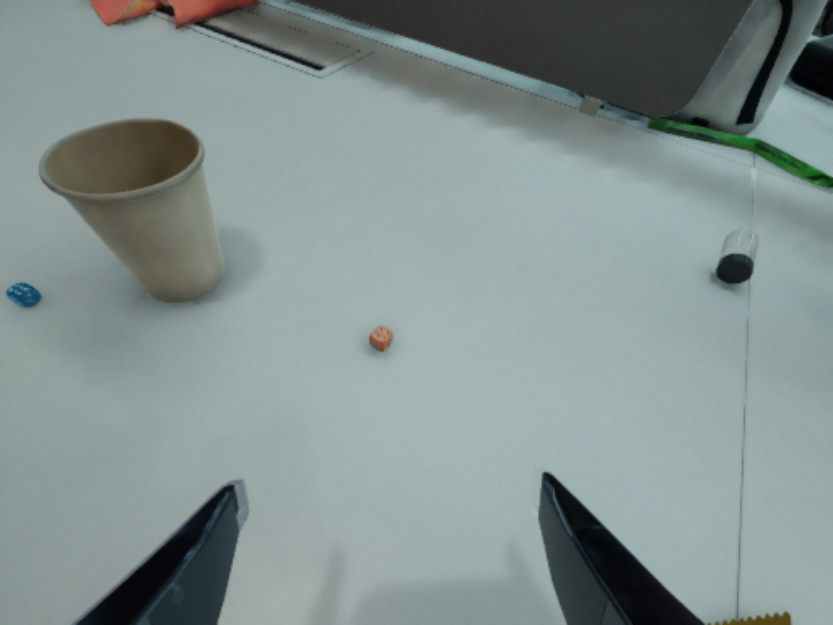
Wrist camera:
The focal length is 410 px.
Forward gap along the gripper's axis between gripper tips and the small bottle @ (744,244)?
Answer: 24.7 cm
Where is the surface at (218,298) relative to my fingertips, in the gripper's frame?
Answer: Left: 12.6 cm, down: 2.8 cm, forward: 18.4 cm
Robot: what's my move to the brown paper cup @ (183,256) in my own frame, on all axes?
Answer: Left: 13.1 cm, up: 1.0 cm, forward: 16.2 cm
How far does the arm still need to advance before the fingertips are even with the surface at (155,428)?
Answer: 9.9 cm
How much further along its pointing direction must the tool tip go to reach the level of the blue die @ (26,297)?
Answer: 16.4 cm
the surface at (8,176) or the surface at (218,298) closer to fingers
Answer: The surface at (218,298)
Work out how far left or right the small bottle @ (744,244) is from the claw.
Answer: Right: 28.3 cm
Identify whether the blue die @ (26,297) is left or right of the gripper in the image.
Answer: Left
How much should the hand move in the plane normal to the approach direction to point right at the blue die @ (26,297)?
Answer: Left: 23.5 cm, down: 1.7 cm
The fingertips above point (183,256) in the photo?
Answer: No
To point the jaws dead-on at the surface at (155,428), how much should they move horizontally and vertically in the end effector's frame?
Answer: Left: 13.4 cm, down: 6.7 cm
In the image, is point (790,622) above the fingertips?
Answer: No
